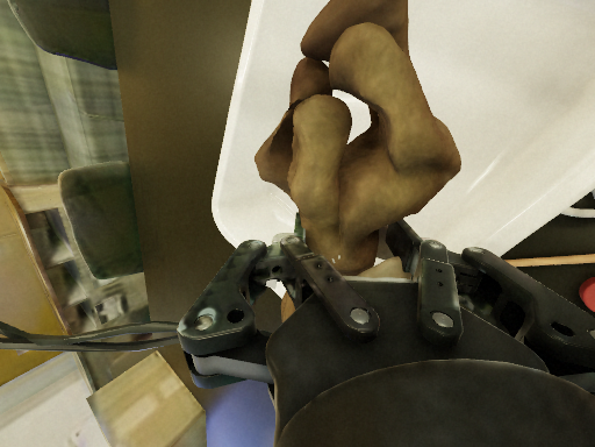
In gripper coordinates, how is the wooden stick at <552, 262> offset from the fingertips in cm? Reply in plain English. 19.4 centimetres right, 4.8 centimetres down and 2.4 centimetres forward, relative to the hand.
